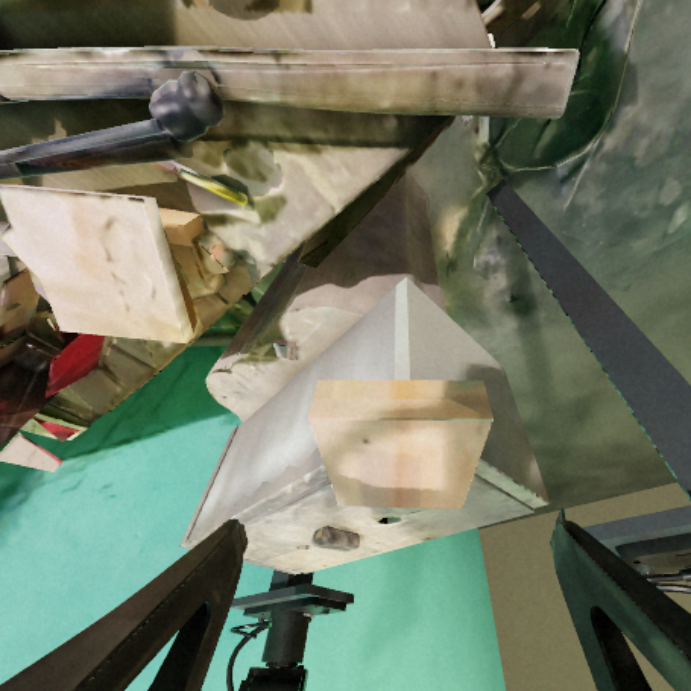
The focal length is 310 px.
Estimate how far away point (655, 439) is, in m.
0.284
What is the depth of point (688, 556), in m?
0.244
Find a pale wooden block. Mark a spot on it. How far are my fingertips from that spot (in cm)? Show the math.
Where the fingertips would meet: at (397, 534), depth ≈ 9.4 cm
Pale wooden block: at (410, 425), depth ≈ 12.4 cm
Forward = object depth − fingertip depth = 12.4 − 9.4 = 3.0 cm
Right of the fingertips ≈ 0.6 cm
Down from the fingertips ≈ -2.7 cm
Distance = √(forward² + right² + down²) = √(3.0² + 0.6² + (-2.7)²) = 4.1 cm
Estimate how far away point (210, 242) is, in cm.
21.8
